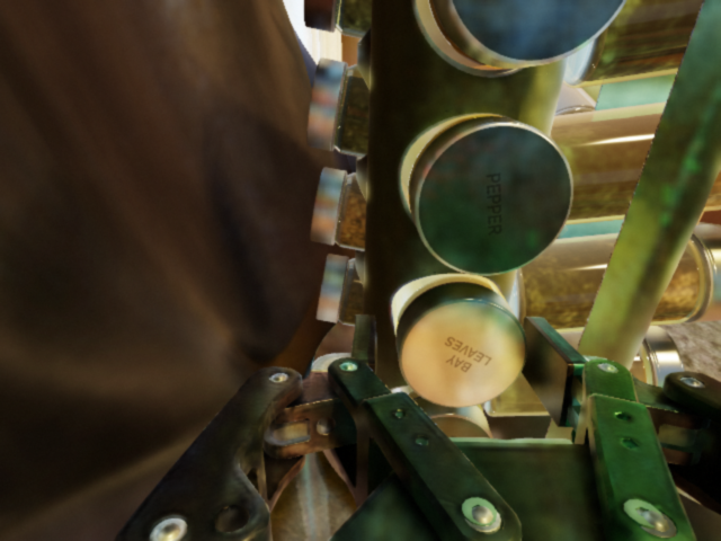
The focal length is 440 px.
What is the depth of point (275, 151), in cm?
35.9
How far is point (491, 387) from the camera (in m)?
0.15
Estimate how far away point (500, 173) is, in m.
0.12
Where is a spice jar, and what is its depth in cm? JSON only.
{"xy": [474, 218], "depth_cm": 12.3}
